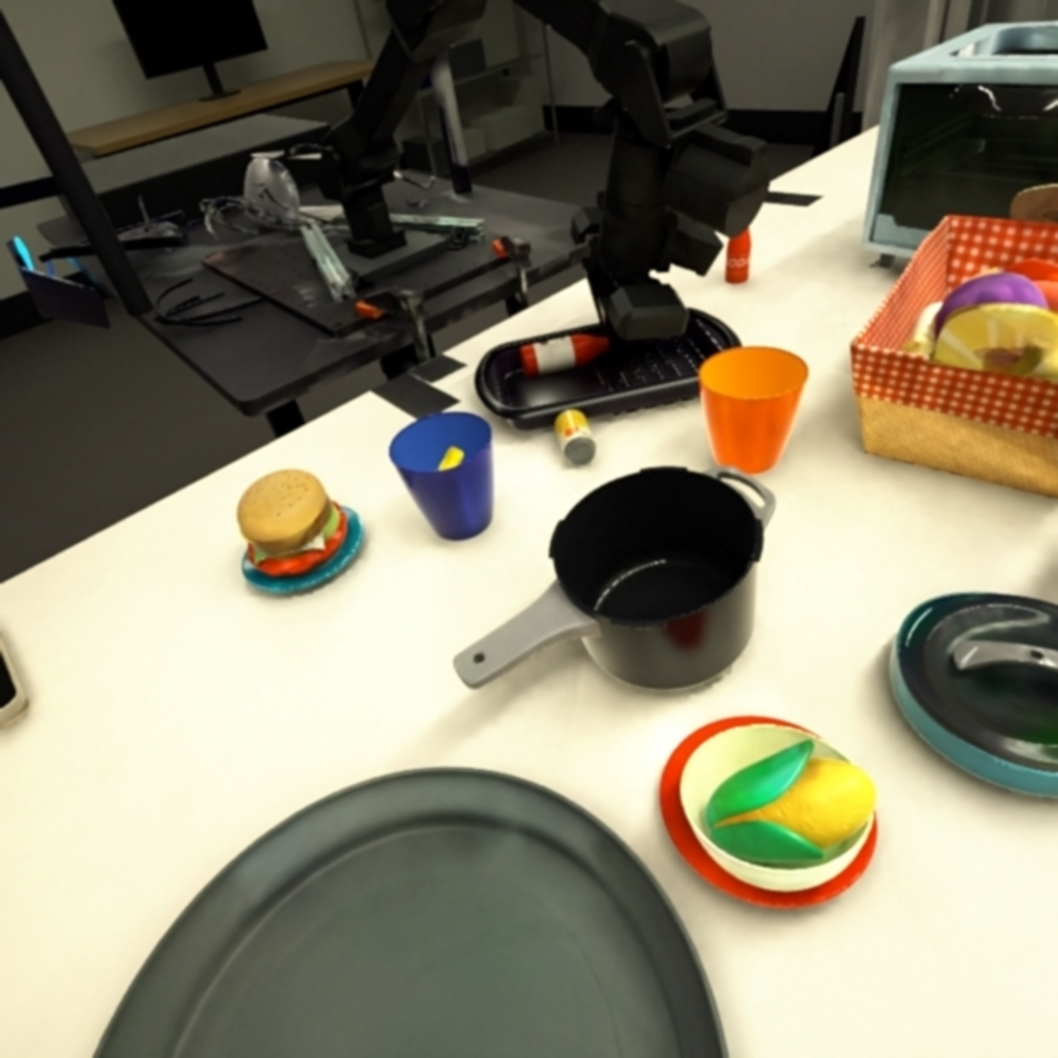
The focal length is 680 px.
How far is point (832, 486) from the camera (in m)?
0.519
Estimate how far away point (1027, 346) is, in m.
0.424
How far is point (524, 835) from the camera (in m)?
0.344
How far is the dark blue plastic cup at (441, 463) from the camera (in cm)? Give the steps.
True span ≈ 9.8 cm
Edges: (441, 412), (441, 538)
Span in the image = 538 - 412 = 126 px
Depth = focal length * true span / span in the image = 680 * 9.8 / 126 = 52.9 cm
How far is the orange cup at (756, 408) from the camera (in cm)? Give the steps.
True span ≈ 7.4 cm
Edges: (700, 390), (794, 421)
Span in the image = sqrt((794 - 700)^2 + (421 - 390)^2) = 99 px
Depth = focal length * true span / span in the image = 680 * 7.4 / 99 = 50.8 cm
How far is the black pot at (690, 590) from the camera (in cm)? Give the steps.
True span ≈ 12.0 cm
Edges: (614, 478), (614, 677)
Span in the image = 677 - 478 = 199 px
Depth = focal length * true span / span in the image = 680 * 12.0 / 199 = 41.0 cm
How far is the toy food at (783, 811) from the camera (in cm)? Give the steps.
True span ≈ 7.4 cm
Edges: (717, 845), (865, 772)
Span in the image = sqrt((865 - 717)^2 + (845 - 772)^2) = 165 px
Depth = focal length * true span / span in the image = 680 * 7.4 / 165 = 30.5 cm
